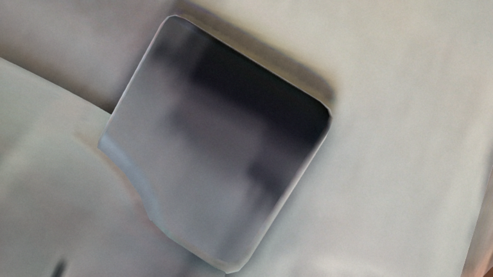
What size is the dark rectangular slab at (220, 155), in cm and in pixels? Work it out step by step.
True size ≈ 6.1 cm
Edges: (121, 95), (288, 196)
Size in pixels = √((288 - 121)² + (196 - 95)²) = 195 px
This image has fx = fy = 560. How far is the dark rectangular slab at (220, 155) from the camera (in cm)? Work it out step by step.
Distance from the camera = focal length · true size / size in pixels = 560 · 6.1 / 195 = 17.5 cm
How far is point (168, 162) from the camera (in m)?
0.166
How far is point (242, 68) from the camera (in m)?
0.180
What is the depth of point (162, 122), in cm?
17.1
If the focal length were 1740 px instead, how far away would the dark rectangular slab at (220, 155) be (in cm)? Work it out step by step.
Distance from the camera = focal length · true size / size in pixels = 1740 · 6.1 / 195 = 54.4 cm
